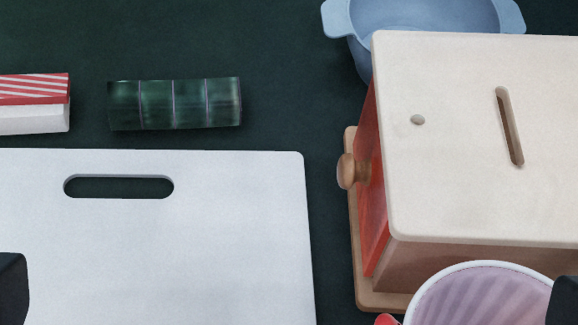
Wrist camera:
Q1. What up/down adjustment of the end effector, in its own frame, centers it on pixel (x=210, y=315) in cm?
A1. Moving 17.4 centimeters down aligns it.

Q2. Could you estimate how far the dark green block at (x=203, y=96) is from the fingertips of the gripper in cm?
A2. Distance is 39.5 centimeters.

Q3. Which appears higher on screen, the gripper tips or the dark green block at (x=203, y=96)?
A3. In the photo, the dark green block at (x=203, y=96) appears higher than the gripper tips.

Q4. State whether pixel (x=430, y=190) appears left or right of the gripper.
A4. Right!

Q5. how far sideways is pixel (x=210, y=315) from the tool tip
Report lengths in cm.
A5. 2.7 centimeters to the left, approximately.

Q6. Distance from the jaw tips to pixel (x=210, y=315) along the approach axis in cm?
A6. I'd say 27.8 centimeters.

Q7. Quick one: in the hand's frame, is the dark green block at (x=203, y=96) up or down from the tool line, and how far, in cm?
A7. Move the gripper 5.2 centimeters down.

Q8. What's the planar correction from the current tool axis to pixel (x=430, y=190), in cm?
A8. It's 9.7 centimeters to the right and 7.1 centimeters down in the gripper's frame.

